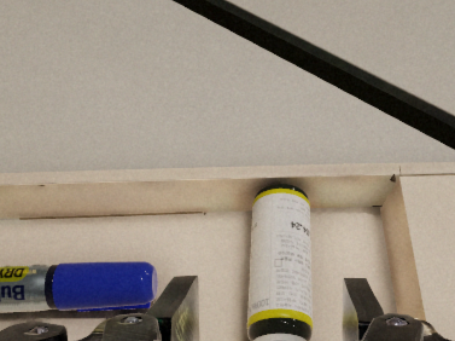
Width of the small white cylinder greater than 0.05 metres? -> No.
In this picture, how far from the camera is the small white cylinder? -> 0.210 metres from the camera.
